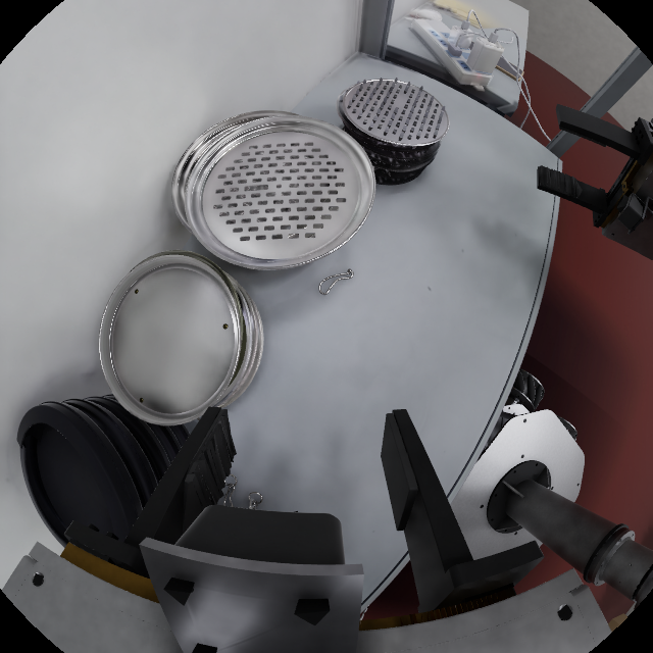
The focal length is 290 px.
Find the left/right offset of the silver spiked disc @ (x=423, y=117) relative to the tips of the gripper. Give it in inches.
4.5 inches right.
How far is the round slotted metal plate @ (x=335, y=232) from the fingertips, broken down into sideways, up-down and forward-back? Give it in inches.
0.6 inches right, then 3.6 inches up, then 4.5 inches forward.
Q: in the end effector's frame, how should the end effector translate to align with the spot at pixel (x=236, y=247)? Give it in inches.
2.3 inches left, then 3.2 inches up.
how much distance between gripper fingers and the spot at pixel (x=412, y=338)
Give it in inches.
Approximately 7.8 inches.
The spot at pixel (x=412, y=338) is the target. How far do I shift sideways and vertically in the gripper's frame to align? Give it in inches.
3.9 inches right, then 0.5 inches down.
